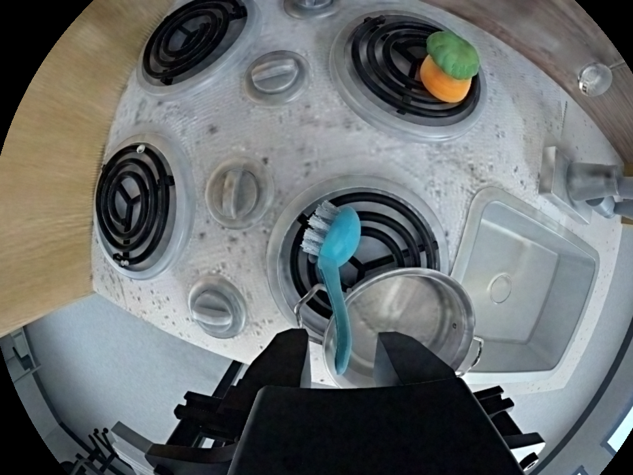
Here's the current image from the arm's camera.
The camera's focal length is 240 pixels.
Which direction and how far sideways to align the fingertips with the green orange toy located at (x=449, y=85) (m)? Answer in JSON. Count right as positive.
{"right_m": 0.070}
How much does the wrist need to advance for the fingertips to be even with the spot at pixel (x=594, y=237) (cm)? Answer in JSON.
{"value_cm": 8.9}
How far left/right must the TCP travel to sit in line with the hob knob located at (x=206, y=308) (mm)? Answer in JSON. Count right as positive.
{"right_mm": -104}
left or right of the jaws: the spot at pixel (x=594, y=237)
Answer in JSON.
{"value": "right"}
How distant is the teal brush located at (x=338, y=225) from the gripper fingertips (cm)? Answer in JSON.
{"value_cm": 5.6}
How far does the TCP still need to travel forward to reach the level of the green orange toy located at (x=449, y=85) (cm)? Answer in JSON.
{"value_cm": 4.7}
